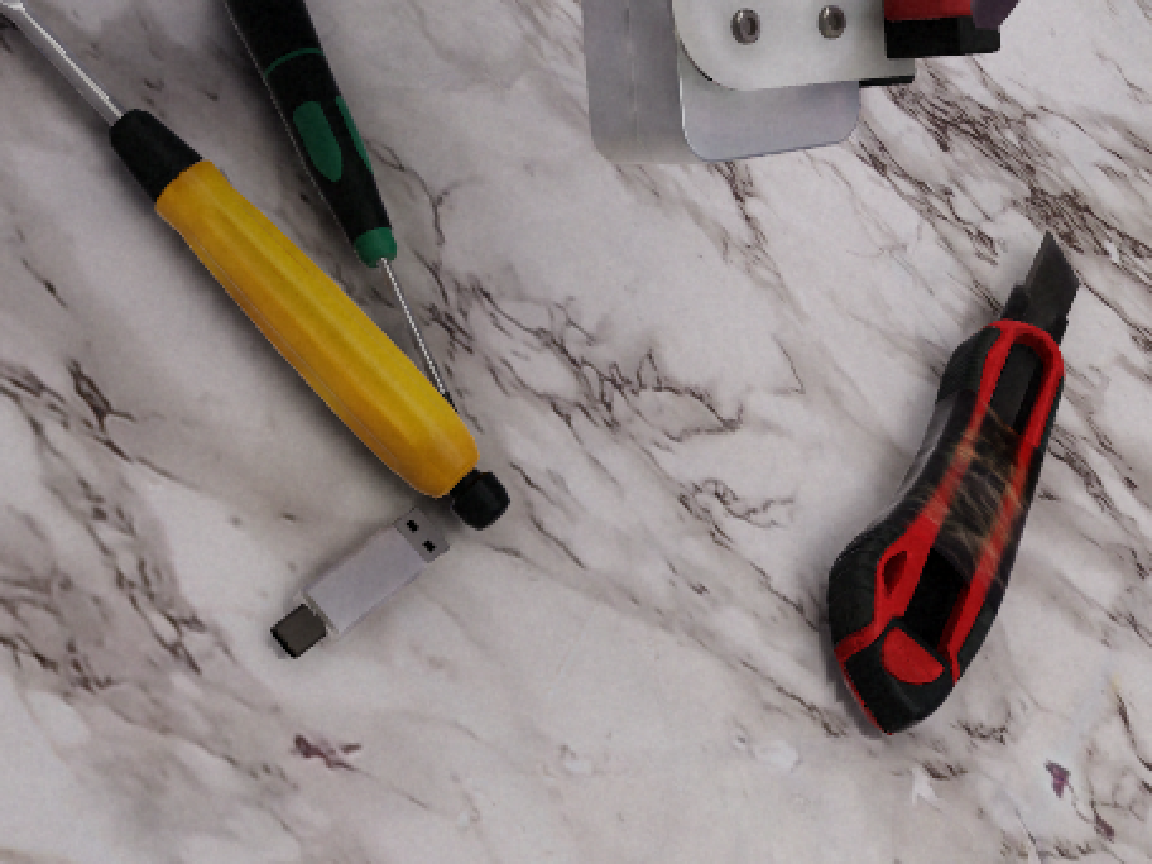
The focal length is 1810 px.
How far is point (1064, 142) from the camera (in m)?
0.605
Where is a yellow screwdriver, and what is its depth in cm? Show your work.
Position in the image: (210, 226)
Opposite edges: (207, 269), (265, 216)
Size in the image = sqrt((265 - 207)^2 + (269 - 216)^2) = 79 px
Real size: about 1.7 cm
Distance = focal length * real size / size in the image = 1810 * 1.7 / 79 = 38.9 cm
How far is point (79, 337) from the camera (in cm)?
38.4
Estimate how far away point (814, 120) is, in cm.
30.6
